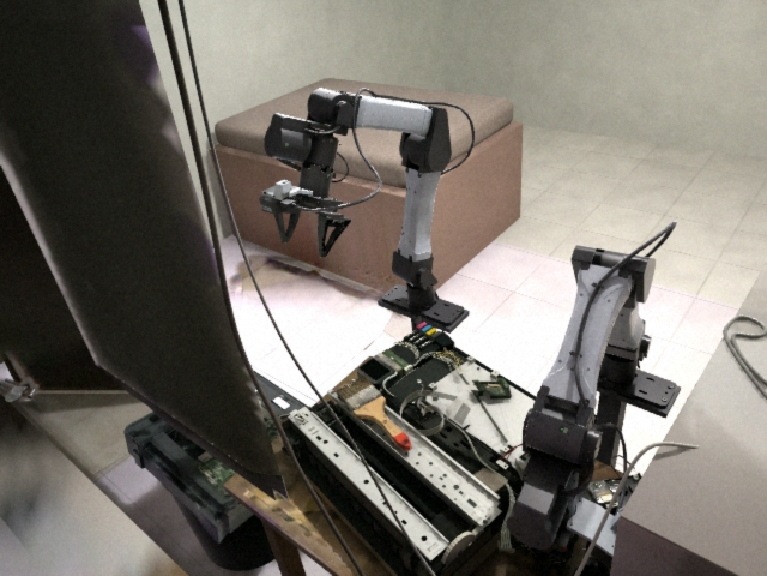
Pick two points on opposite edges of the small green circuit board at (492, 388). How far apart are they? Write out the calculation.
Real size ≈ 5.9 cm
Endpoints: (476, 388), (509, 388)
Size in pixels = 509 − 476 = 33 px
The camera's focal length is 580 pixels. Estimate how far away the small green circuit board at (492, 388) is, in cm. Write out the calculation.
Distance = focal length × real size / size in pixels = 580 × 5.9 / 33 = 103.7 cm
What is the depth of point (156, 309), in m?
0.817
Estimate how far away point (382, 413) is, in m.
1.004
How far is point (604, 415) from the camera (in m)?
1.157
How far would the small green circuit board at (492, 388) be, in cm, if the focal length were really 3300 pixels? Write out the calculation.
Distance = focal length × real size / size in pixels = 3300 × 5.9 / 33 = 590.0 cm
